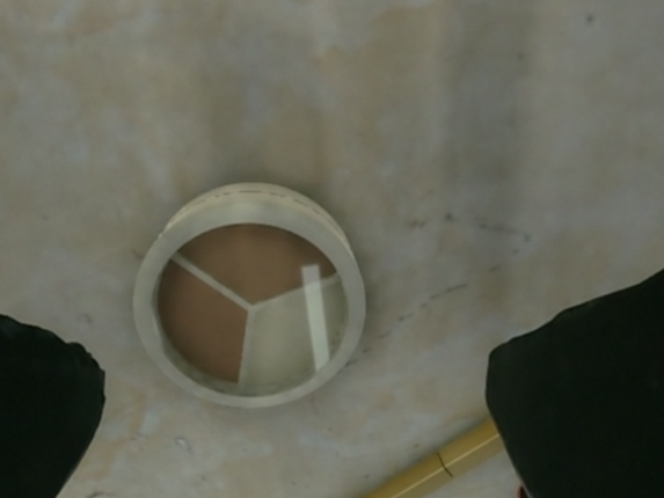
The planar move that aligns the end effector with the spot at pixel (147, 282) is 3 centimetres left and 1 centimetre up.
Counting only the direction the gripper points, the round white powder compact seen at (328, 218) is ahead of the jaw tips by 3 centimetres.
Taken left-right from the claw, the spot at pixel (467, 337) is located 5 centimetres right.
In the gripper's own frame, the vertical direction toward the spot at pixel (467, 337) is down.
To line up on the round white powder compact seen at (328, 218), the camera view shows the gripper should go up.
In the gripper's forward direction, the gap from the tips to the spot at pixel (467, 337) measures 4 centimetres.
